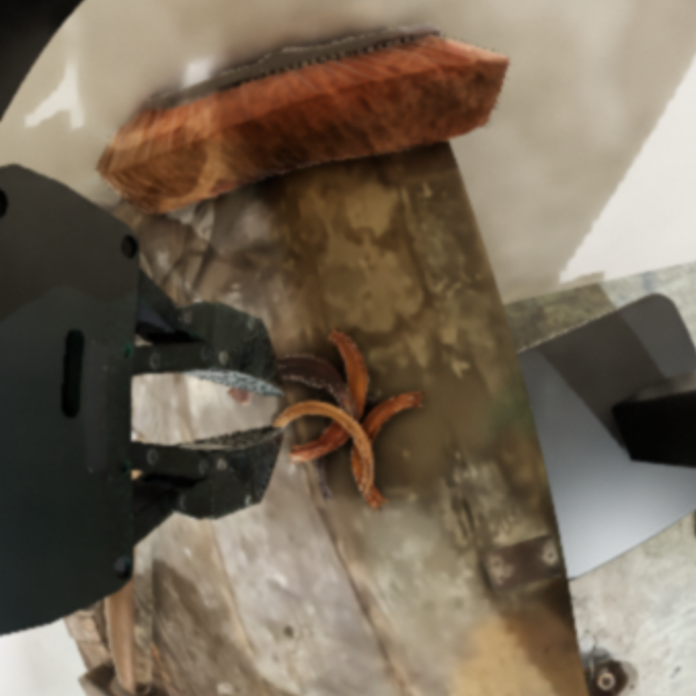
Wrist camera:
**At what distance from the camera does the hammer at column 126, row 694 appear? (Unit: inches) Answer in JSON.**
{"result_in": 9.8}

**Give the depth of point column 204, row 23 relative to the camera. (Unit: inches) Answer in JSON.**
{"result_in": 9.9}

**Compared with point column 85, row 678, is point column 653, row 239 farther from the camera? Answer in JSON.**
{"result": true}

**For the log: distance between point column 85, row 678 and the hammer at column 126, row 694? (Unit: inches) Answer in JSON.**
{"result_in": 2.1}

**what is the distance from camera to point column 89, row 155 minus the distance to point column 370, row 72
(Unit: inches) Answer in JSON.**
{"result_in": 4.1}

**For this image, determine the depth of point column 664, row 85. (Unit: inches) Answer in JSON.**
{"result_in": 13.1}

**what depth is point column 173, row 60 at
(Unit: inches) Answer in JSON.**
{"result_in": 11.0}

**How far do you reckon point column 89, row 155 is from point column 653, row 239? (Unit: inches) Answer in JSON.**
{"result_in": 47.9}

